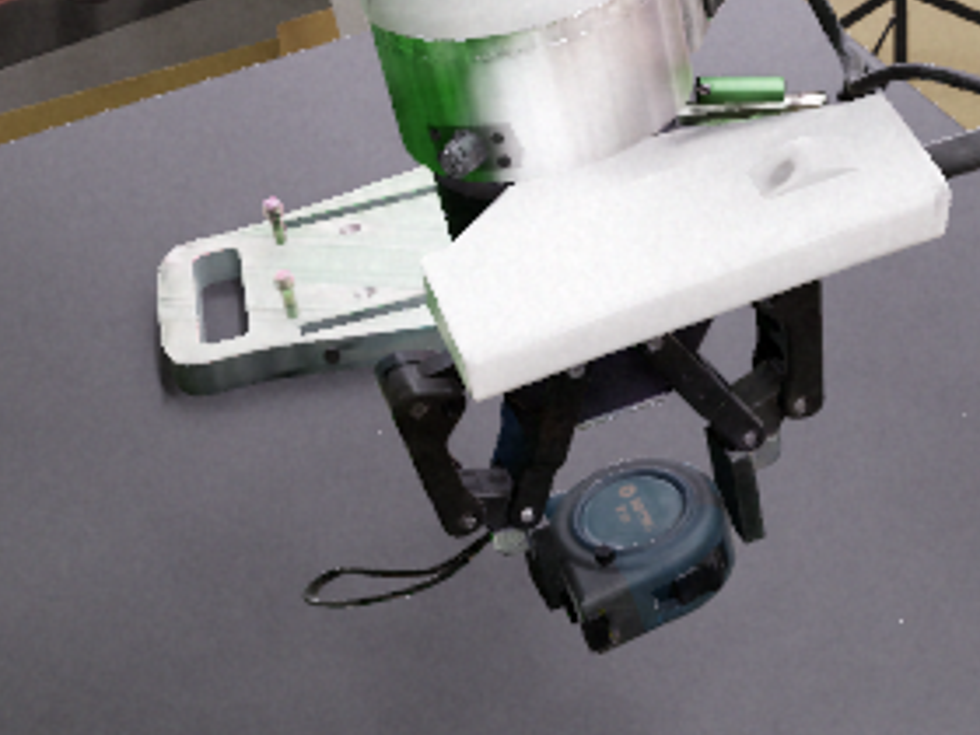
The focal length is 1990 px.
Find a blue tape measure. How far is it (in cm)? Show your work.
Pixel: (621, 561)
Edges: (564, 578), (724, 505)
Apparent size = √((724 - 564)² + (578 - 505)²) = 176 px
Real size ≈ 5.8 cm
Depth = focal length · real size / apparent size = 1990 · 5.8 / 176 = 65.6 cm
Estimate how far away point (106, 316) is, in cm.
113.7
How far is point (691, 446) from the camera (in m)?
0.92
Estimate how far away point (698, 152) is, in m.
0.53
